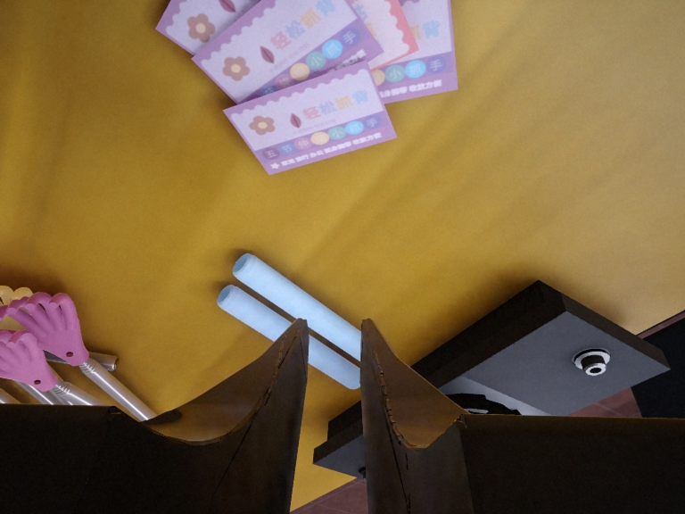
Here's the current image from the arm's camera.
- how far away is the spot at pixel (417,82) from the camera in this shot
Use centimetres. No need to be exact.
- approx. 17 centimetres
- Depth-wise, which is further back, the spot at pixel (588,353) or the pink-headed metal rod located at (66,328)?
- the pink-headed metal rod located at (66,328)
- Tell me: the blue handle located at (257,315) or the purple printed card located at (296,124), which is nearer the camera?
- the purple printed card
